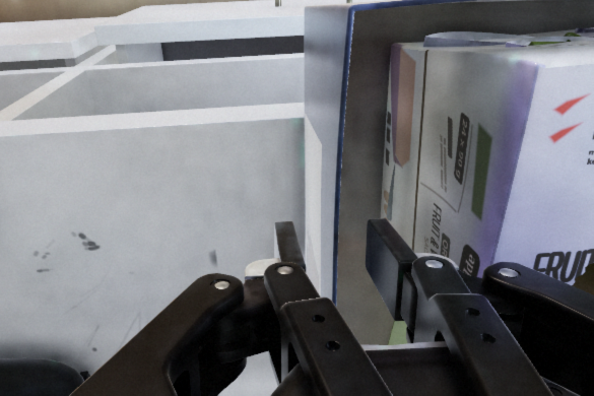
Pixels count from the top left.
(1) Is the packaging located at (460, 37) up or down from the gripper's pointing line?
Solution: Move the gripper up.
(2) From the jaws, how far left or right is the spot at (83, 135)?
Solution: 136 millimetres left or so.
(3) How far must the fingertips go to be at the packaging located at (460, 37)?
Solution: Close to 158 millimetres.
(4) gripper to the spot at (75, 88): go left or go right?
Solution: Hmm, left.
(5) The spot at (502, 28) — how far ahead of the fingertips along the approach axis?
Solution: 110 millimetres ahead.
